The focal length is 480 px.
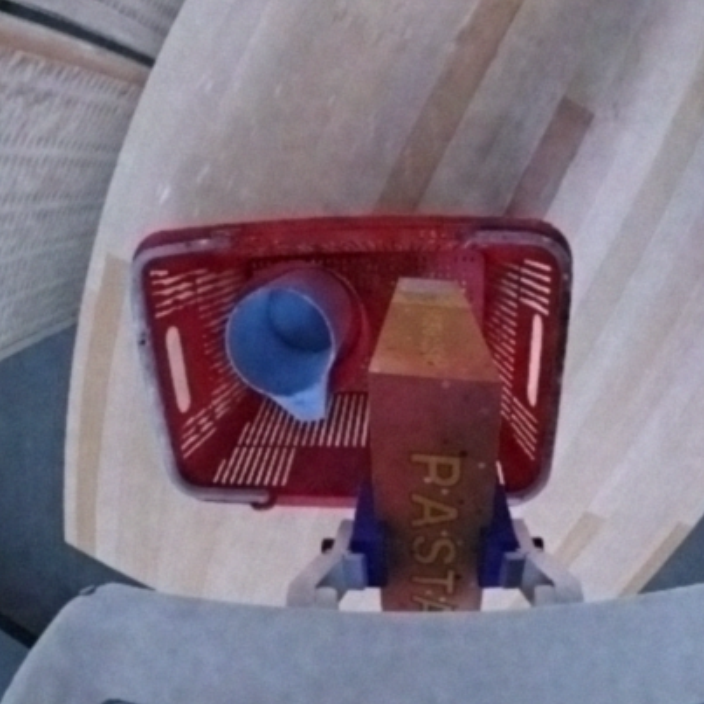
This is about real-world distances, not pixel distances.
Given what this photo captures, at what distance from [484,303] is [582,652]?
13.70 inches

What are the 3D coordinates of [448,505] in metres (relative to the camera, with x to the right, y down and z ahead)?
(0.029, 0.047, 0.138)

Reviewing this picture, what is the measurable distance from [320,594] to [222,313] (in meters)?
0.312

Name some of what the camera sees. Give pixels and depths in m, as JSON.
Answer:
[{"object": "red basket", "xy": [165, 250], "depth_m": 0.277}, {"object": "blue cup", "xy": [290, 357], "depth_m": 0.408}]

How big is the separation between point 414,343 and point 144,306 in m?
0.222

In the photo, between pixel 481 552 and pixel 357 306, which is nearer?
pixel 481 552

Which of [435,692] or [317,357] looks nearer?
[435,692]

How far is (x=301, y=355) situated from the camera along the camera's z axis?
1.367 ft

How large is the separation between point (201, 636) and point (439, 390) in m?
0.088

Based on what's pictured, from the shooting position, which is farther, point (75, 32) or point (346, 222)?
point (75, 32)

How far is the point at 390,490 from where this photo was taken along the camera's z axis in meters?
0.140

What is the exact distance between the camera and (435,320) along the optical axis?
183mm

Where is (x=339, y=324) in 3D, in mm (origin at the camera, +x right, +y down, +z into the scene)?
(-9, -20, 346)

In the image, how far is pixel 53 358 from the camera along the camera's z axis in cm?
140.2

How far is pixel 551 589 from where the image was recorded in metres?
0.109

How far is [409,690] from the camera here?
0.255 ft

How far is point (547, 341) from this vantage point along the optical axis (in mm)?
284

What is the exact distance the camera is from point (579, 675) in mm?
74
